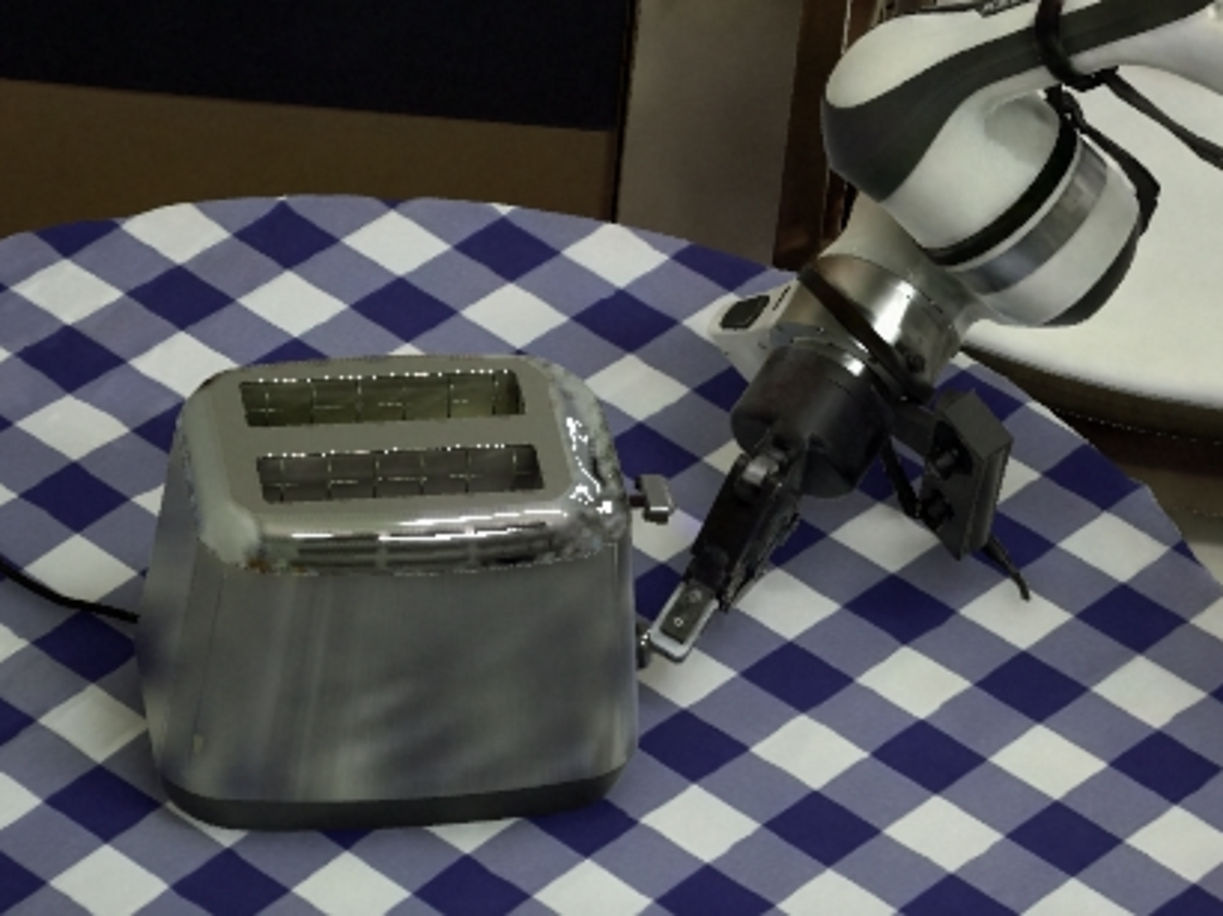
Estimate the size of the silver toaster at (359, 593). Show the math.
Actual size ≈ 24.7 cm
Endpoints: (143, 593), (634, 593)
Size in pixels = 634 - 143 = 491 px
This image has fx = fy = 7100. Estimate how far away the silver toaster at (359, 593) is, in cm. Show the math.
Distance = focal length · actual size / size in pixels = 7100 · 24.7 / 491 = 357.2 cm
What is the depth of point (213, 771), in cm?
347.8
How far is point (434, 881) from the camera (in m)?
3.49
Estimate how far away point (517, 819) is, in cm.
353.1
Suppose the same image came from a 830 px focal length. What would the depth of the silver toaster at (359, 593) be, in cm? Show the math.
Distance = focal length · actual size / size in pixels = 830 · 24.7 / 491 = 41.8 cm
